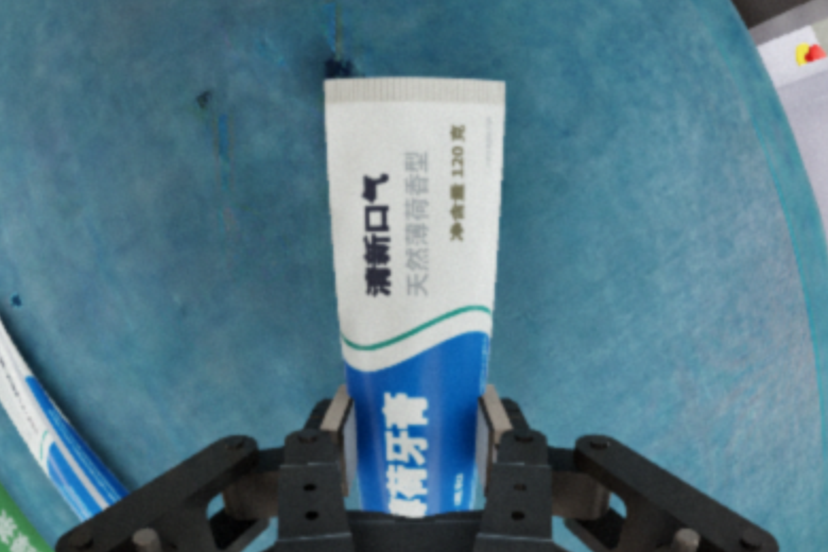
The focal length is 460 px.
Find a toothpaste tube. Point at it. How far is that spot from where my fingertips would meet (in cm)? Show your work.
Where the fingertips would meet: at (416, 418), depth ≈ 15.0 cm
Toothpaste tube: at (440, 183), depth ≈ 13.4 cm
Ahead = object depth − fingertip depth = 13.4 − 15.0 = -1.6 cm
Right of the fingertips ≈ 0.7 cm
Down from the fingertips ≈ -7.4 cm
Straight-line distance = √(ahead² + right² + down²) = √((-1.6)² + 0.7² + (-7.4)²) = 7.6 cm
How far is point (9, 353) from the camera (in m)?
0.19
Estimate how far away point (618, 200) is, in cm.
19.6
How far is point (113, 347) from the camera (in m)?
0.21
